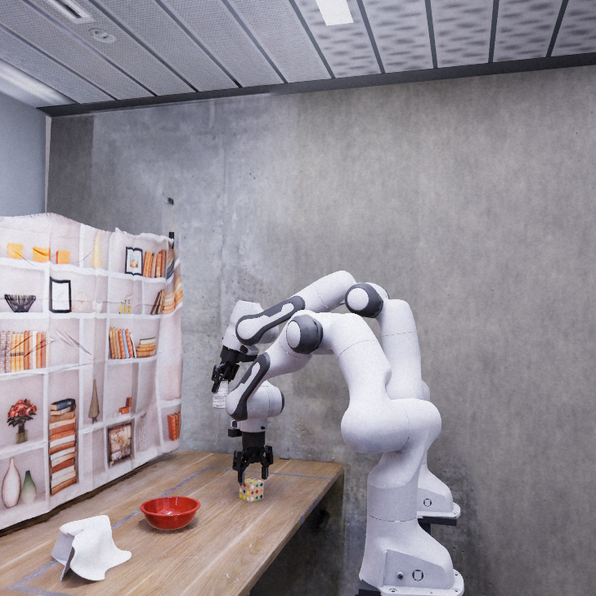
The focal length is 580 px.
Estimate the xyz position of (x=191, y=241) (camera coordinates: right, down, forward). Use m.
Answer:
(-0.475, -0.253, 2.574)

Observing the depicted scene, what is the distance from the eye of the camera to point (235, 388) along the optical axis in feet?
5.674

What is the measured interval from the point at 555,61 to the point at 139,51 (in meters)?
1.540

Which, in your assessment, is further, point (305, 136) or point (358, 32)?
point (305, 136)

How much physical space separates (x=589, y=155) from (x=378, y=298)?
41.77 inches

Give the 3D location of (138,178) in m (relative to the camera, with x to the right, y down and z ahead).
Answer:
(-0.740, -0.555, 2.667)

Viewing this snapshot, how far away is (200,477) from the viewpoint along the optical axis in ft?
6.909

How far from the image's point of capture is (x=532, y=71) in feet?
7.207

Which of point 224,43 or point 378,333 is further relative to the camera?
point 378,333

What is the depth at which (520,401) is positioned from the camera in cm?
215.1

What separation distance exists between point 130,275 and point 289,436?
92.2cm

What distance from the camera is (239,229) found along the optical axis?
2511mm

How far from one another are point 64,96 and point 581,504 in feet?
8.792

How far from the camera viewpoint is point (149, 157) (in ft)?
8.716

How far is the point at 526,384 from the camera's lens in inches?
84.59

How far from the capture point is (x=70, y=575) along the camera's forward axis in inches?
51.07

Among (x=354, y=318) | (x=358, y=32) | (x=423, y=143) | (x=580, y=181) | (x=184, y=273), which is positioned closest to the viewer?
(x=354, y=318)
